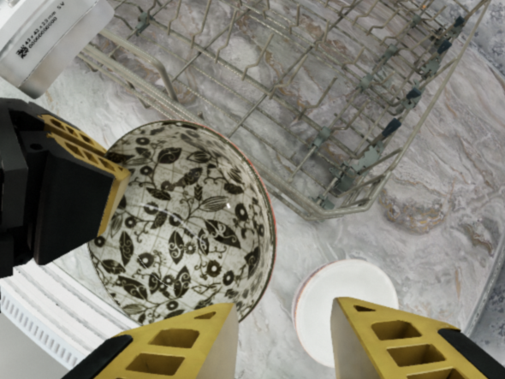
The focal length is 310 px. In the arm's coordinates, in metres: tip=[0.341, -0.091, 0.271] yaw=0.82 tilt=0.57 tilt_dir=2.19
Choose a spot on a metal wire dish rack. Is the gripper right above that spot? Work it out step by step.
Metal wire dish rack: at (369, 161)
Where the gripper would land: (250, 262)
Offset right in the picture ≈ 0.126 m
Offset up in the picture ≈ 0.110 m
Picture right, in the arm's axes = (cos(yaw), sin(yaw)) = (cos(0.82), sin(0.82)) = (0.682, 0.731)
Picture up, in the arm's axes = (-sin(yaw), cos(yaw)) = (-0.731, 0.682)
Move = offset right × picture right + offset up × picture up = 0.126 × (0.682, 0.731) + 0.110 × (-0.731, 0.682) = (0.006, 0.167) m
Target = tip + move = (0.341, -0.091) + (0.006, 0.167) = (0.347, 0.076) m
Distance to move = √(0.006² + 0.167²) = 0.167 m
Lined up (within 0.02 m)? 0.167 ≥ 0.02, so no
